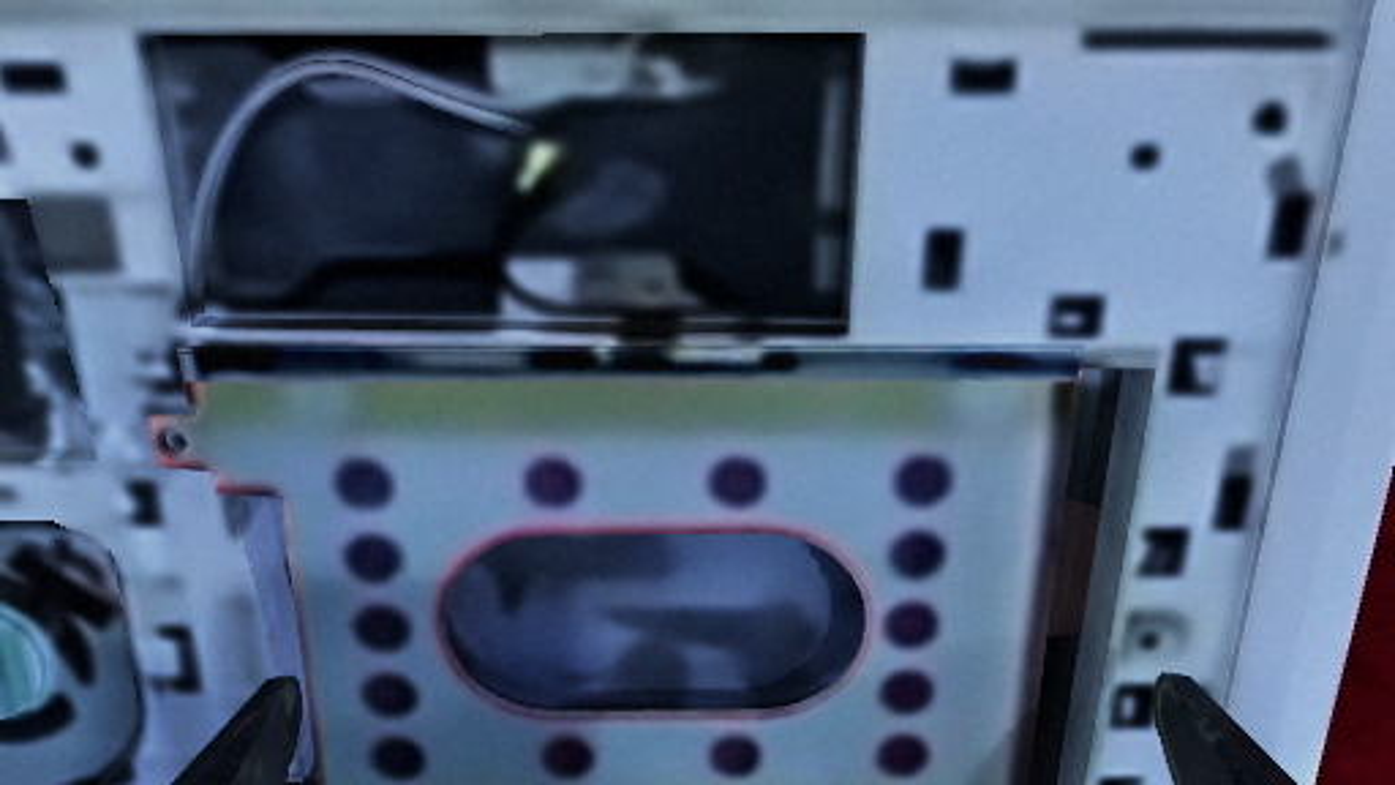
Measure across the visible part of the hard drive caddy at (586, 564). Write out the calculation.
True span ~ 10.1 cm
Endpoints: (288, 564), (1094, 564)
Span in pixels = 1094 - 288 = 806 px
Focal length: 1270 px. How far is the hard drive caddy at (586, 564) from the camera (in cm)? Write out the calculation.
Depth = focal length * true span / span in pixels = 1270 * 10.1 / 806 = 15.9 cm
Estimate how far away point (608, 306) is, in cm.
14.4
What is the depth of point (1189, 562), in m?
0.154
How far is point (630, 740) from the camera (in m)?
0.163
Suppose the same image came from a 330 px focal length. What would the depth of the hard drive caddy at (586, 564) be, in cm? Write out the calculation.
Depth = focal length * true span / span in pixels = 330 * 10.1 / 806 = 4.1 cm
